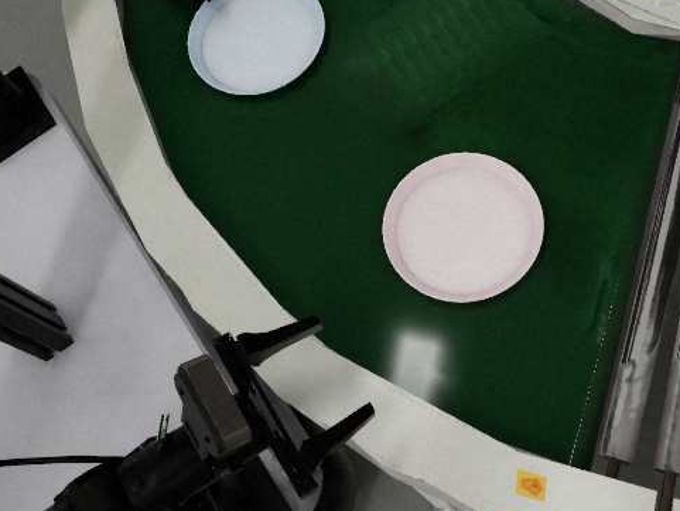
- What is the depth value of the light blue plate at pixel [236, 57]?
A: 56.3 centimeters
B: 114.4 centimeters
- B
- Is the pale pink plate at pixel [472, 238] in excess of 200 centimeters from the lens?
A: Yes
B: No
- B
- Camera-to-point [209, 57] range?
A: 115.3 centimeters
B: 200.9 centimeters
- A
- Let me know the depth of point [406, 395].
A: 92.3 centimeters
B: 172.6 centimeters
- A
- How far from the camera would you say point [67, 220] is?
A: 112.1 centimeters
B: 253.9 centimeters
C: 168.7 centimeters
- A
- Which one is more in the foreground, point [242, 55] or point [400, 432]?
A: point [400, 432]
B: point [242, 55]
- A
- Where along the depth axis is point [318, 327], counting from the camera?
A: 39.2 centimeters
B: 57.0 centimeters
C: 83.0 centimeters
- C
